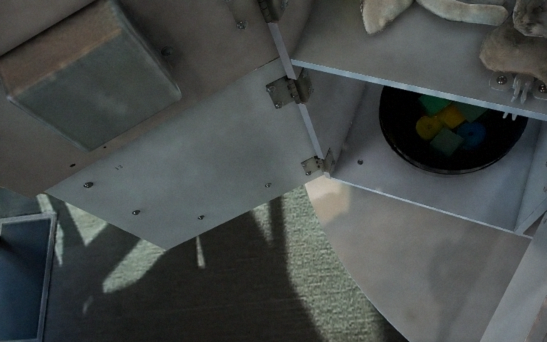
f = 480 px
Operator: Farther one, pixel column 453, row 154 or pixel column 501, row 310? Tell me briefly.
Robot: That's pixel column 453, row 154.
Operator: Length of the straight line joining the blue wheel seen at column 476, row 142 and pixel column 292, row 45? Answer in millimetres. Tell me briefly.
Robot: It's about 321 mm.
Operator: the depth at the blue wheel seen at column 476, row 142? Answer in millimetres. Tell me briefly.
Robot: About 604 mm from the camera.
Operator: Estimate depth: pixel column 292, row 45. Answer in millimetres. Tell me briefly.
Robot: Roughly 401 mm from the viewpoint.
Operator: Of the two, pixel column 527, row 87 and pixel column 473, row 180, which is closest to the camera? Tell me briefly.
Robot: Looks like pixel column 527, row 87.
Operator: For this image, determine the depth of pixel column 330, row 177. Answer in millimetres. Tell me briefly.
Robot: It's roughly 668 mm from the lens.
